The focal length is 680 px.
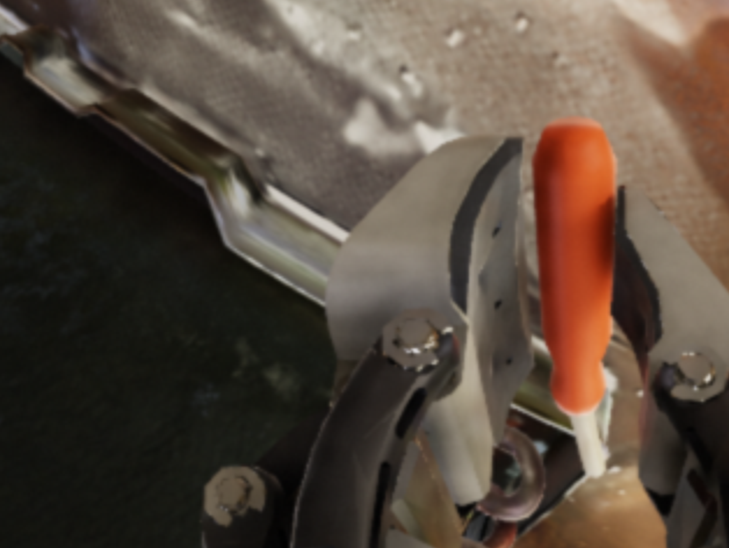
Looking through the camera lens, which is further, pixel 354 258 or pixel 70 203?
pixel 70 203

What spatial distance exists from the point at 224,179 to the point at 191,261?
0.104 feet

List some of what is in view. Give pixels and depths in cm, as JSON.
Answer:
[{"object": "red screwdriver", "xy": [586, 235], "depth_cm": 11.3}]

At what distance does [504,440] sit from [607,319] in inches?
4.70

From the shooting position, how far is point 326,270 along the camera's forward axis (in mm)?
248

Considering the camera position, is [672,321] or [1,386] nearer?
[672,321]

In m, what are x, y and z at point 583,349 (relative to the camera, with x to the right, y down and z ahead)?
(0.044, 0.016, 0.132)

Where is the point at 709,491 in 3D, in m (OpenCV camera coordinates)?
(0.037, 0.026, 0.068)

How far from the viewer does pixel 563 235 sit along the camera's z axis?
0.115 metres

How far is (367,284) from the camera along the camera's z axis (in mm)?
89

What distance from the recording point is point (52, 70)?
0.261 metres

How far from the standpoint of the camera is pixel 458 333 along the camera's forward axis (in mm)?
88

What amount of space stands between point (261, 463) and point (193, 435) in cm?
11.3

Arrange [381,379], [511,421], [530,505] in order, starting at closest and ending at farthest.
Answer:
[381,379]
[530,505]
[511,421]

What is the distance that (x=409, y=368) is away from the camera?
0.079 meters

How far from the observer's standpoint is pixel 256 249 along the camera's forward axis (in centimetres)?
24.4

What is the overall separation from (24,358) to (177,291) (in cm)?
6.0

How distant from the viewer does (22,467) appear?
17.6cm
